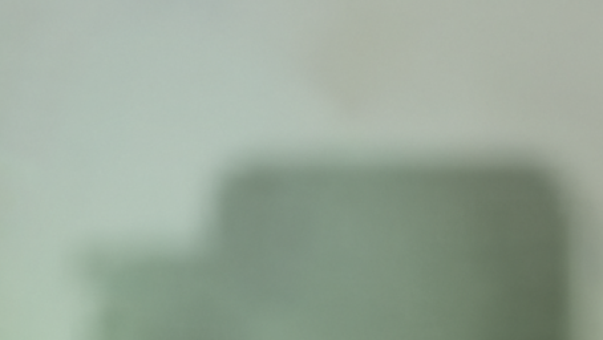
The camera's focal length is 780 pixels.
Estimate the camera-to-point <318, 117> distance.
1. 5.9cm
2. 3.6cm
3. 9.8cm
3. 9.8cm
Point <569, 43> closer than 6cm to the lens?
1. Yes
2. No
2. No
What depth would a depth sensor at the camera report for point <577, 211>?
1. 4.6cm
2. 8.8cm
2. 8.8cm
